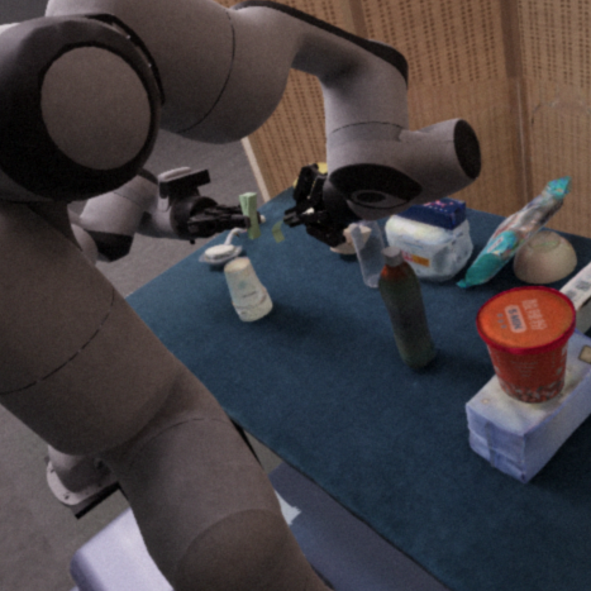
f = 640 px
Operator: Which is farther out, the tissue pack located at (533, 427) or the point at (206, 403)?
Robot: the tissue pack located at (533, 427)
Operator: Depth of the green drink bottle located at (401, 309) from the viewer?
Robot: about 0.968 m
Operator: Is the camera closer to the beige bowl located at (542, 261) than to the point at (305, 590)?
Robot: no
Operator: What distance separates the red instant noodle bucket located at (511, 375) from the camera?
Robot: about 0.801 m
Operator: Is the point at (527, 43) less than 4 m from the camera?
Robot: yes
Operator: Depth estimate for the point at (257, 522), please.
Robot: about 0.482 m
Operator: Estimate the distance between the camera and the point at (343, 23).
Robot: about 1.801 m
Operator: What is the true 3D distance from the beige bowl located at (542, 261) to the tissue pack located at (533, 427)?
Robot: about 0.423 m
